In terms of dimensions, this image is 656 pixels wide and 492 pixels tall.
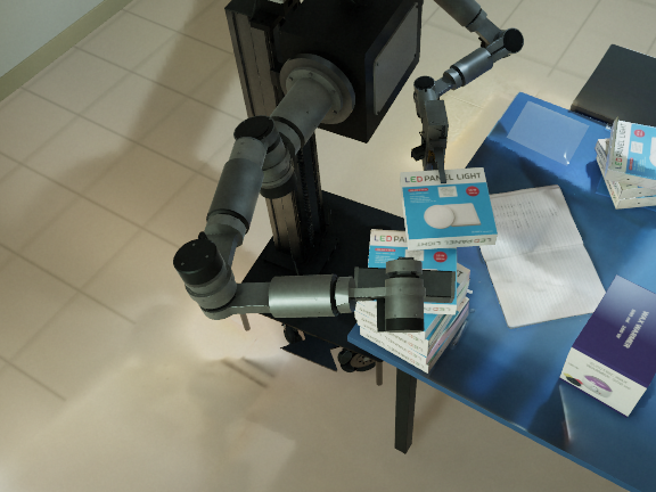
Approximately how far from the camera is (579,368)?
4.605 ft

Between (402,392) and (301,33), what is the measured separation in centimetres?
94.7

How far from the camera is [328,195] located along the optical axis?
7.723ft

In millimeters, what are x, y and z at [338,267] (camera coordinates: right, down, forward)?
(33, 65, 2181)

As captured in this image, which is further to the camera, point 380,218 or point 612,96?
point 380,218

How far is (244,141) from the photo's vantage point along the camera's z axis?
1167 millimetres

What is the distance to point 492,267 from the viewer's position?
166.1 cm

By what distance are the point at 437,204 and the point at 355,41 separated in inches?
14.23

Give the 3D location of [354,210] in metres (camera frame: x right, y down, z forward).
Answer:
(0.087, -0.117, 2.309)

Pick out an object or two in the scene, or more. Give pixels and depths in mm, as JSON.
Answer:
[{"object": "open lined notebook", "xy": [536, 243], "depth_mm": 1691}, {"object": "box", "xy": [374, 337], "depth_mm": 1549}, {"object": "purple printed carton", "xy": [624, 327], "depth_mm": 1370}, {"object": "translucent plastic sheet", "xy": [559, 128], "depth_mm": 1884}]

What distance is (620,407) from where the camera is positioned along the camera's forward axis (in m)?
1.410

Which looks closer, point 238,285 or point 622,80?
point 238,285

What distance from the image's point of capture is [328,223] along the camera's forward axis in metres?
2.283

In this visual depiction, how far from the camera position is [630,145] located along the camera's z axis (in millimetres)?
1719

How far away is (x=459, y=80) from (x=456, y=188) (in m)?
0.367

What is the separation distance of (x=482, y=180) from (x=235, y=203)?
60.4 centimetres

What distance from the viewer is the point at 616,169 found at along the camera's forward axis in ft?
5.499

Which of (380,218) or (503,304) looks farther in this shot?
(380,218)
